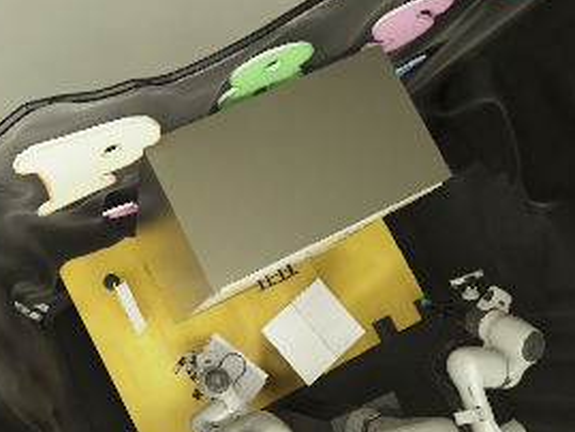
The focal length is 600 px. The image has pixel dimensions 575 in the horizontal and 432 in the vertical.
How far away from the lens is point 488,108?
8.668 ft

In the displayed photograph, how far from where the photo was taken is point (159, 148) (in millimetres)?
1132

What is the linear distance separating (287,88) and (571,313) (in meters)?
1.79

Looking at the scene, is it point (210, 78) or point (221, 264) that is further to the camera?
point (221, 264)

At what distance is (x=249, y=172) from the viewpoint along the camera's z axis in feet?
3.83

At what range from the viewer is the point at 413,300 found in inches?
92.89

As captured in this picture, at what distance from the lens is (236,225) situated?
44.69 inches

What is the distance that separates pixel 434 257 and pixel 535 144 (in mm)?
1114

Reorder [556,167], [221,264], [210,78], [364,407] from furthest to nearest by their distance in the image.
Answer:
[556,167] > [364,407] > [221,264] > [210,78]

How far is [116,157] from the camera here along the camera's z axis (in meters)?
1.11

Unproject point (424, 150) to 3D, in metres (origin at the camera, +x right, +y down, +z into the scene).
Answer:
(0.267, -0.129, 1.278)

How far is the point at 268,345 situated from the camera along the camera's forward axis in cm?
216.7

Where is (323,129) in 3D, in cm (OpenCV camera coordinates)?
(6.3, -17.0, 123.2)

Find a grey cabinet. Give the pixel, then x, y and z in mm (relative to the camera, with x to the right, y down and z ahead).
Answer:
[278,178], at (-25, -71, 1181)

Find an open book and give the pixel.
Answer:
(317, 324)

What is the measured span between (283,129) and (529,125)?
132.9 cm

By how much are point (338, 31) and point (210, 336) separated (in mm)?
1255

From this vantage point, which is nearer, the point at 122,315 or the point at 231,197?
the point at 231,197

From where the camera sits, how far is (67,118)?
0.92 metres
